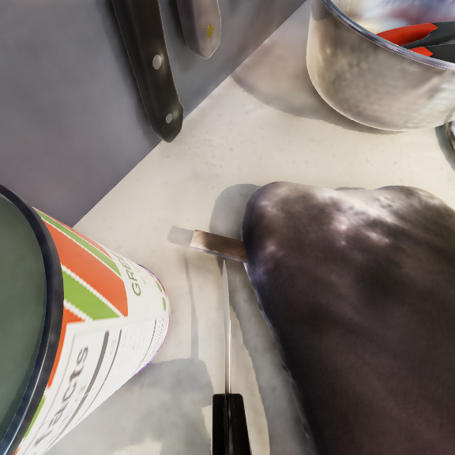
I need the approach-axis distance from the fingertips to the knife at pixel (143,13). ~1 centimetre
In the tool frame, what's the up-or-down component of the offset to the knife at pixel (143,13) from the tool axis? up by 19 centimetres
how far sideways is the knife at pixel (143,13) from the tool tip left by 4 centimetres
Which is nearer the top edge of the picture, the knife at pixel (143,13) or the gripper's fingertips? the knife at pixel (143,13)
